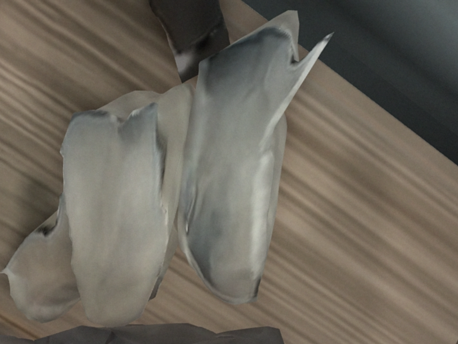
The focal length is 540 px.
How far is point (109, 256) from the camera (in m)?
0.160
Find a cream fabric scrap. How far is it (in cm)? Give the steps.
Location: (111, 223)
Endpoints: (64, 137), (277, 198)
Span in the image = √((277 − 64)² + (198 − 137)²) = 222 px
True span ≈ 7.2 cm
Depth = focal length × true span ÷ span in the image = 540 × 7.2 ÷ 222 = 17.5 cm
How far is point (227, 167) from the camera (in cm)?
16.7
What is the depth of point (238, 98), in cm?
16.9
